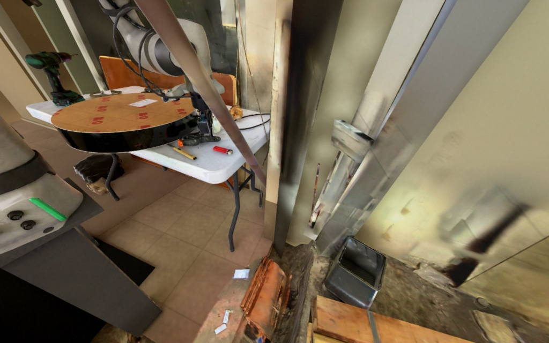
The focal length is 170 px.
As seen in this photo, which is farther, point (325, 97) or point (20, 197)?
point (325, 97)

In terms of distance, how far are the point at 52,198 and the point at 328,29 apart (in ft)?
2.39

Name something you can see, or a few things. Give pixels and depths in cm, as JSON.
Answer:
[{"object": "black bin", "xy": [351, 266], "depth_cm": 79.4}, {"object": "black spring clamp", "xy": [195, 140], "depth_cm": 66.5}, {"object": "brown pipe", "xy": [176, 42], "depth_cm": 27.0}, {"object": "roof tiles", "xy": [272, 281], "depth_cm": 92.7}]

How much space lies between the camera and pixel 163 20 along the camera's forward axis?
24.4 cm

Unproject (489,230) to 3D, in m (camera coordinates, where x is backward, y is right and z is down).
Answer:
(-0.595, 0.736, 0.201)

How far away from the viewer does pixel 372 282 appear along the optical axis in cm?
74.6

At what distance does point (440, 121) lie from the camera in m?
0.51

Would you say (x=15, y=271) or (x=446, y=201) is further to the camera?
(x=446, y=201)

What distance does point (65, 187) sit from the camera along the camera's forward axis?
0.40 meters

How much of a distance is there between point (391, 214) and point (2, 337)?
65.77 inches

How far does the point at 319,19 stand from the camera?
43.2 centimetres

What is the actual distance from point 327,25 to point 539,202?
77.7 cm

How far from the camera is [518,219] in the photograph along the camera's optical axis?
0.54 m

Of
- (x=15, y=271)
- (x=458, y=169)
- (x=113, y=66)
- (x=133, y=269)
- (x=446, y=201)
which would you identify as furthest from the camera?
(x=113, y=66)

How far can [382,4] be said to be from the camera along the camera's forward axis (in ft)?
1.48

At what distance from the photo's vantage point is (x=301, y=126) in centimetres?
60.4

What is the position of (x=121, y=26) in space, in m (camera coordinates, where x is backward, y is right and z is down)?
(-0.430, -0.377, -0.358)

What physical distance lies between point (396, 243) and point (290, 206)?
51.2 centimetres
